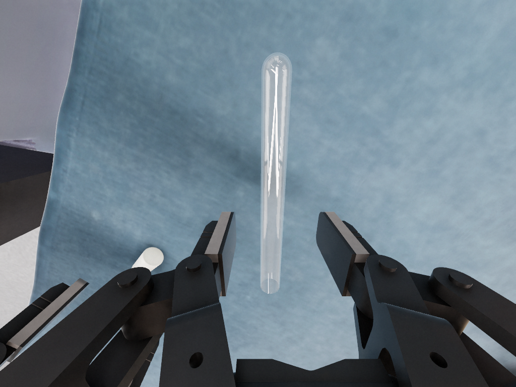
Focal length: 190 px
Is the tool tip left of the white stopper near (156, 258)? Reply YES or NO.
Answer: NO.
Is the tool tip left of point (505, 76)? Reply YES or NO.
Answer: YES.
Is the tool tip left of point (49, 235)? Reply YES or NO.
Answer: NO.
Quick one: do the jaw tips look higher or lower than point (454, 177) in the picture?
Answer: The jaw tips are lower in the picture.
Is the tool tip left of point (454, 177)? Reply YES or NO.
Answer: YES.
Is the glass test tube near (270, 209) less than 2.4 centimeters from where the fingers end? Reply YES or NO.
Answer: NO.
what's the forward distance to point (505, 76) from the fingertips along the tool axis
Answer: I'd say 0.062 meters.
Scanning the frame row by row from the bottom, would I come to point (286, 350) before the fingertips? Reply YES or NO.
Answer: YES.
